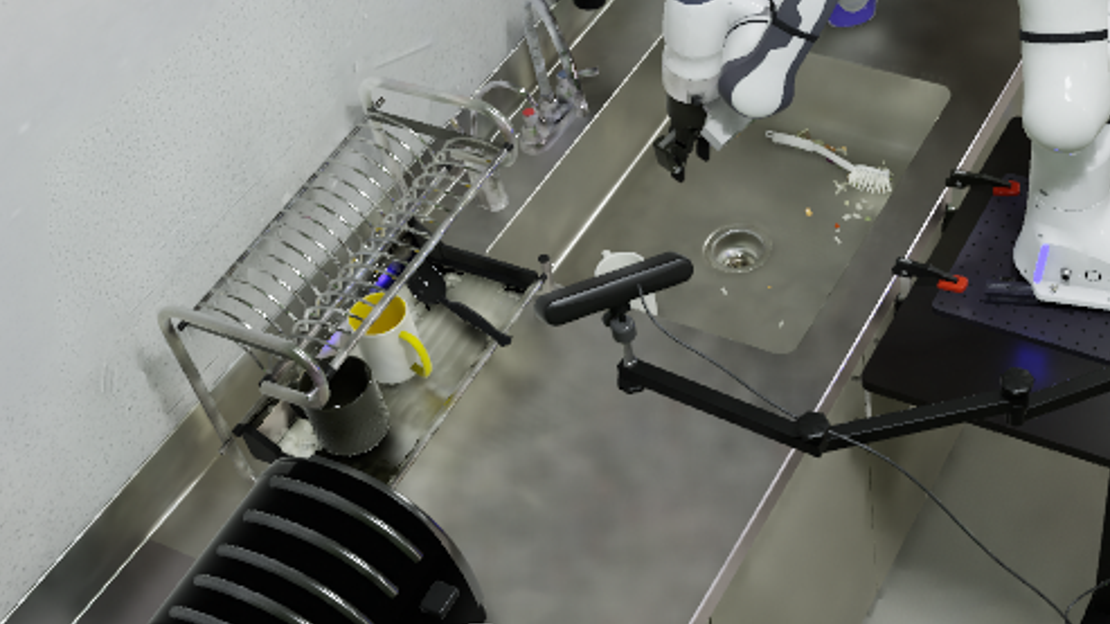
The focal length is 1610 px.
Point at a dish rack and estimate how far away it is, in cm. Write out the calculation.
Pixel: (284, 438)
Opposite edges: (227, 455), (515, 132)
Apparent size = √((515 - 227)² + (455 - 132)²) = 433 px
Actual size ≈ 57.7 cm
Depth = focal length × actual size / apparent size = 1610 × 57.7 / 433 = 214.5 cm
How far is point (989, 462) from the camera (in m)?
3.22
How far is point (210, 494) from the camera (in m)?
2.21
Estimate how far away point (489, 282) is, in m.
2.37
